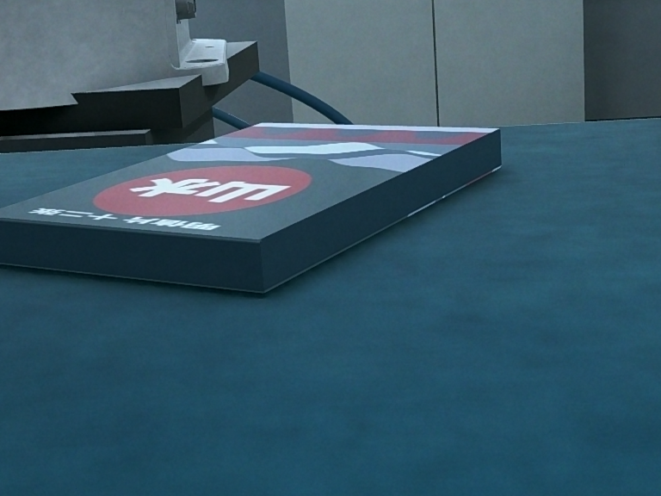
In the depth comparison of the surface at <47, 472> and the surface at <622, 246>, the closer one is the surface at <47, 472>.
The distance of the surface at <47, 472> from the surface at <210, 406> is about 1.4 in.
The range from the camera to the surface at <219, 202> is 13.3 in.
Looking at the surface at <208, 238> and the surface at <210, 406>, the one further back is the surface at <208, 238>.
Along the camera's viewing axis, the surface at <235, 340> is 10.6 in out.
